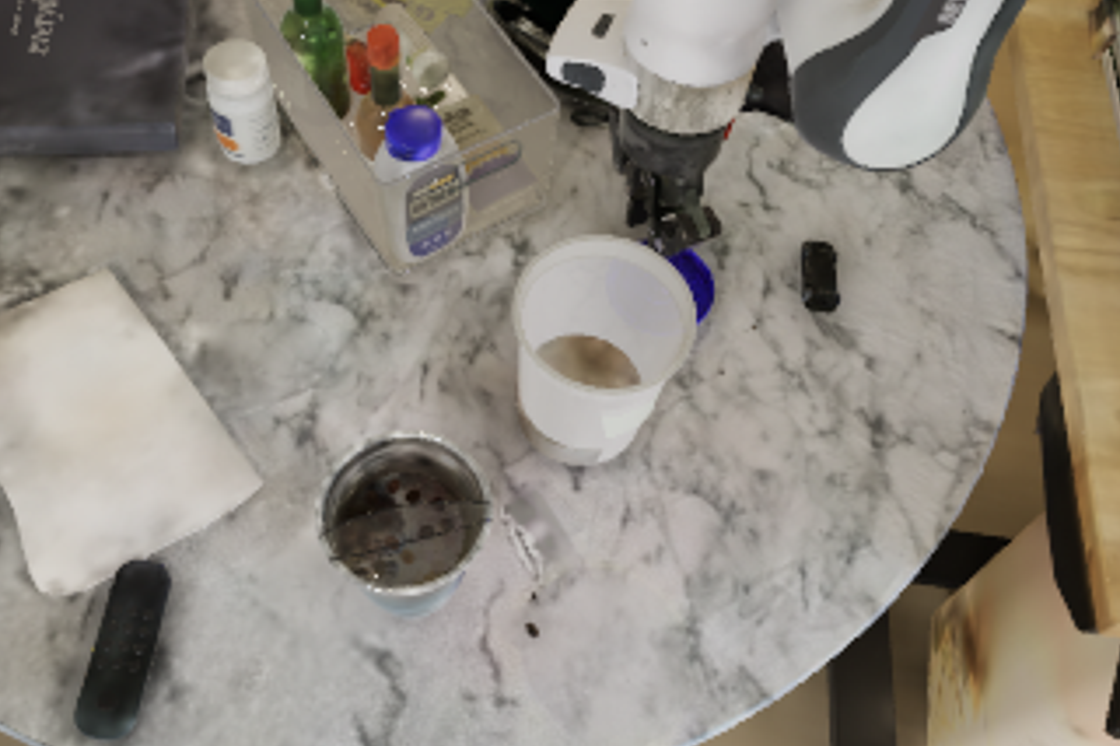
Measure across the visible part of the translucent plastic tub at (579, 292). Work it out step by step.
Physical size ~ 11.1 cm
Opposite edges: (518, 350), (688, 350)
Size in pixels = 688 - 518 = 170 px
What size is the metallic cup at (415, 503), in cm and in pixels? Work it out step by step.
Physical size ~ 10.0 cm
Opposite edges: (347, 581), (464, 448)
Size in pixels = sqrt((464 - 347)**2 + (581 - 448)**2) = 177 px
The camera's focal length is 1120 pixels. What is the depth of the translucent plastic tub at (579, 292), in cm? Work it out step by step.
Depth = focal length * physical size / size in pixels = 1120 * 11.1 / 170 = 73.1 cm
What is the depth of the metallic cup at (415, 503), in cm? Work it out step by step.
Depth = focal length * physical size / size in pixels = 1120 * 10.0 / 177 = 63.3 cm
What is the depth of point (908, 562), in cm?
77.1
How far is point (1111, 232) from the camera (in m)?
0.867
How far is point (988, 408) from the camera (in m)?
0.842
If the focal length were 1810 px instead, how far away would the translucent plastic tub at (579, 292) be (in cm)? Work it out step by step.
Depth = focal length * physical size / size in pixels = 1810 * 11.1 / 170 = 118.2 cm
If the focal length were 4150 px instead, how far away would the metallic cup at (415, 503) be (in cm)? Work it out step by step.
Depth = focal length * physical size / size in pixels = 4150 * 10.0 / 177 = 234.5 cm
